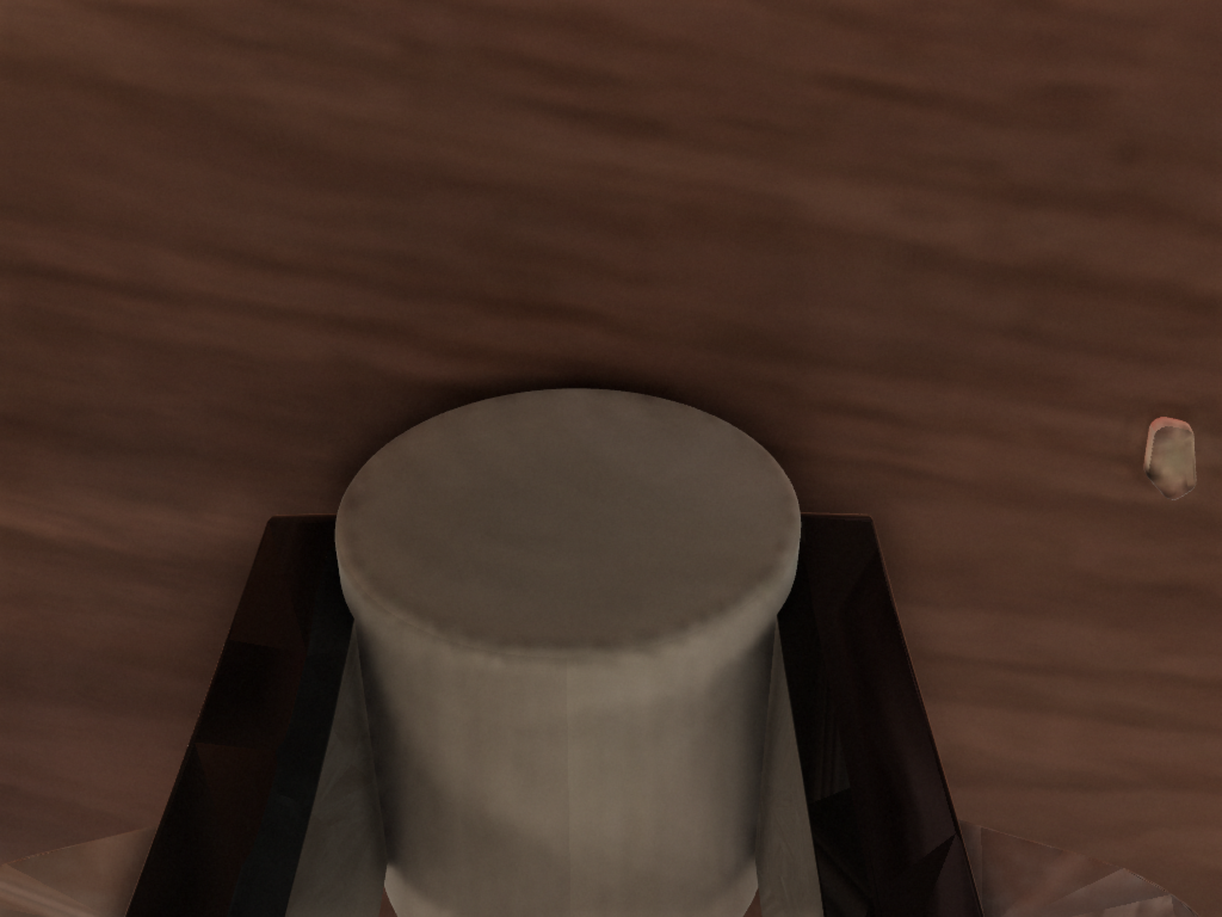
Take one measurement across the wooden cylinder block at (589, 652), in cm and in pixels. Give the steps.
Physical span ≈ 2.4 cm
Edge pixels: (359, 652), (772, 652)
Span in the image = 772 - 359 = 413 px
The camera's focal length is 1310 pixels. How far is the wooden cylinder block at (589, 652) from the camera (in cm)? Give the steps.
Distance from the camera = focal length · physical span / span in the image = 1310 · 2.4 / 413 = 7.6 cm
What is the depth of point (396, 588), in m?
0.073
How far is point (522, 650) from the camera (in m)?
0.069
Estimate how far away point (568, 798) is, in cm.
7.4
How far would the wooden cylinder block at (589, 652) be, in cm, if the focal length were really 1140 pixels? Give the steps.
Distance from the camera = focal length · physical span / span in the image = 1140 · 2.4 / 413 = 6.6 cm
